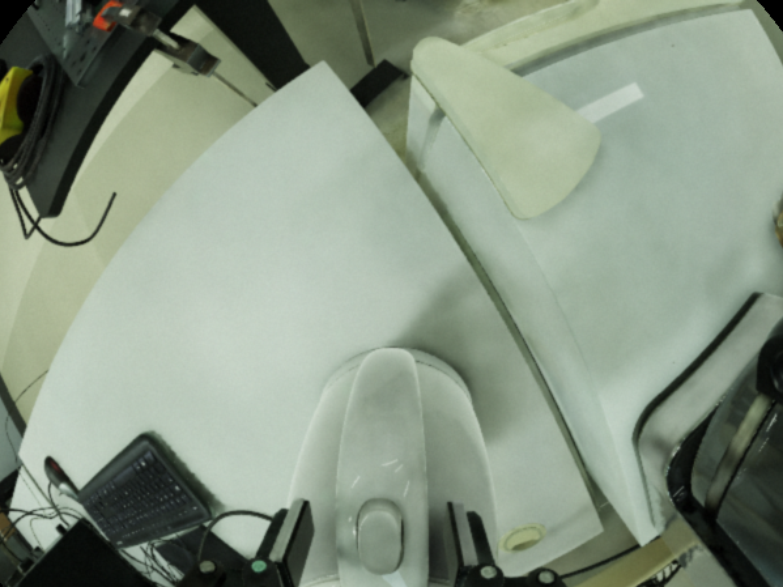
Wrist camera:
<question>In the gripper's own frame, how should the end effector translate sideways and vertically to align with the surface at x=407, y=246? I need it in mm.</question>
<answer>To line the gripper up with the surface at x=407, y=246 in its own frame, it should move 18 millimeters to the right and 119 millimeters up.</answer>
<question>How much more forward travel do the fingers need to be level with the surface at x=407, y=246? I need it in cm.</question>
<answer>Measured along the approach axis, the fingertips are short of the surface at x=407, y=246 by 19.1 centimeters.</answer>
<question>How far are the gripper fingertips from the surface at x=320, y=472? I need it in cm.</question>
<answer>The distance from the fingertips to the surface at x=320, y=472 is 5.1 centimeters.</answer>
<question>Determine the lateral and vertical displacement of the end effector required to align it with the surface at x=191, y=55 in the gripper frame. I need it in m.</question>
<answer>To line the gripper up with the surface at x=191, y=55 in its own frame, it should move 0.179 meters to the left and 0.308 meters up.</answer>
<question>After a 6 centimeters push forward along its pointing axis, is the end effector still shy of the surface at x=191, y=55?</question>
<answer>yep</answer>
